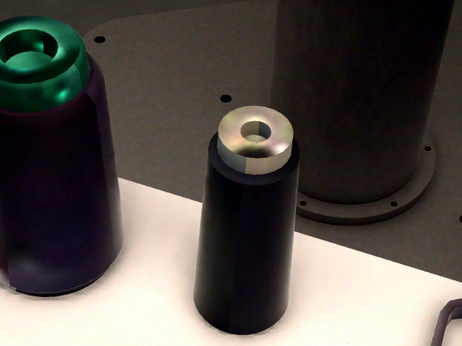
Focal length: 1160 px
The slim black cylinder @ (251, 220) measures 3.6 cm across.
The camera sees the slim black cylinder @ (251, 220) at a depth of 43.2 cm.
